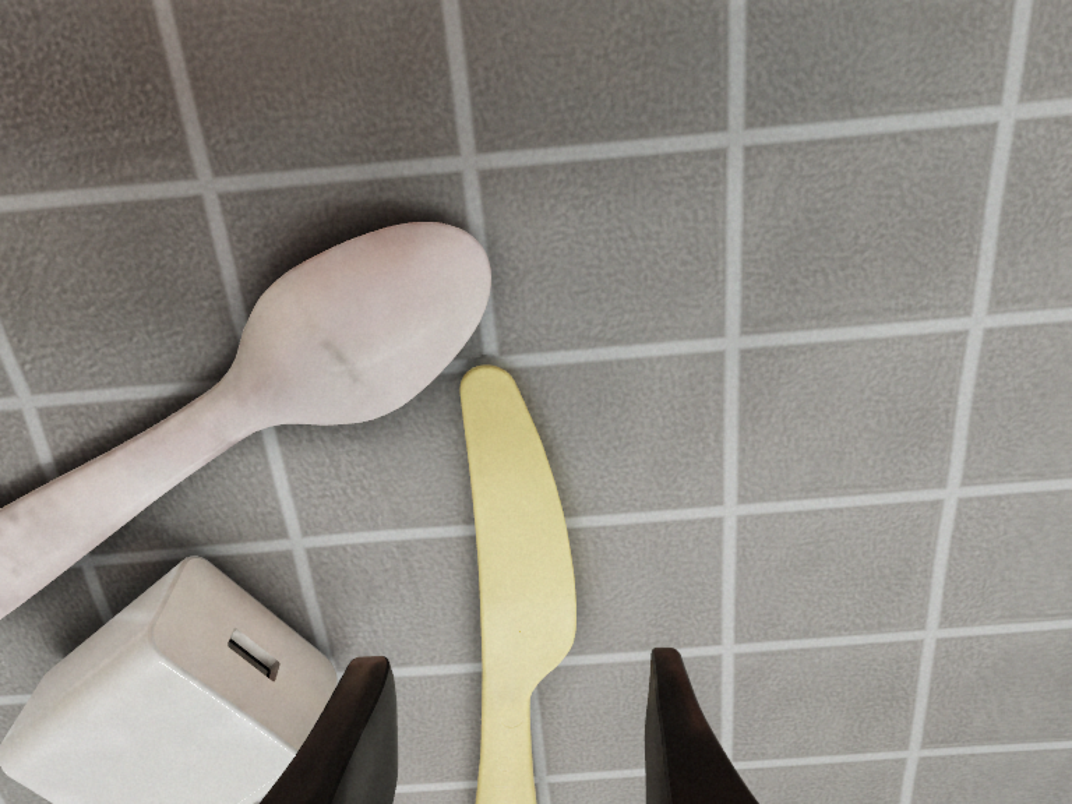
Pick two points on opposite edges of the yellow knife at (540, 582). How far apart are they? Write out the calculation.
Real size ≈ 2.1 cm
Endpoints: (479, 585), (574, 581)
Size in the image = sqrt((574 - 479)^2 + (585 - 581)^2) = 95 px
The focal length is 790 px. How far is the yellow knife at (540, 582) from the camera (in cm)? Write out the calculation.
Depth = focal length * real size / size in the image = 790 * 2.1 / 95 = 17.5 cm
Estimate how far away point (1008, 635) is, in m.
0.19
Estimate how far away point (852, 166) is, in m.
0.14
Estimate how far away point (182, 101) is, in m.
0.14
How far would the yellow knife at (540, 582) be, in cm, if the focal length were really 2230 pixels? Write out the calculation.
Depth = focal length * real size / size in the image = 2230 * 2.1 / 95 = 49.3 cm
